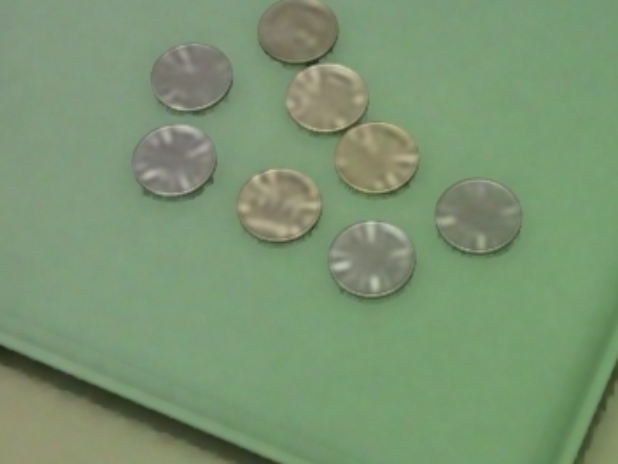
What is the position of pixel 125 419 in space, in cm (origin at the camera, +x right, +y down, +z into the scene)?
(-4.8, 4.9, 49.6)

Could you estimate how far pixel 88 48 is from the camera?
1.815ft

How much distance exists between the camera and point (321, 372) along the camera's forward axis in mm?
497

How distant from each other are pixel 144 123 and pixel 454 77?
3.55 inches

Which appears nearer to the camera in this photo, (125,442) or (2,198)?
(125,442)

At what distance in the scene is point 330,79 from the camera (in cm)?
54.0

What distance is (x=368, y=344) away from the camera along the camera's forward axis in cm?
50.0

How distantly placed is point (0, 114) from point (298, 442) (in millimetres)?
136

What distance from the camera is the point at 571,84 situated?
53.7 centimetres

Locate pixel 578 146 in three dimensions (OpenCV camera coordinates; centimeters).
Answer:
(7.6, -2.4, 52.7)

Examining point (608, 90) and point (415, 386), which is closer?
point (415, 386)

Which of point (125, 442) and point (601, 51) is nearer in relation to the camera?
point (125, 442)

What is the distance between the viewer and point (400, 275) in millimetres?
507

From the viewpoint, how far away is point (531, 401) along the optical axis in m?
0.49

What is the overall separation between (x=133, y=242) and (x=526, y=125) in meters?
0.12

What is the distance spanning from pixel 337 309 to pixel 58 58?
118 millimetres

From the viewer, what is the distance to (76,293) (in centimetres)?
51.3
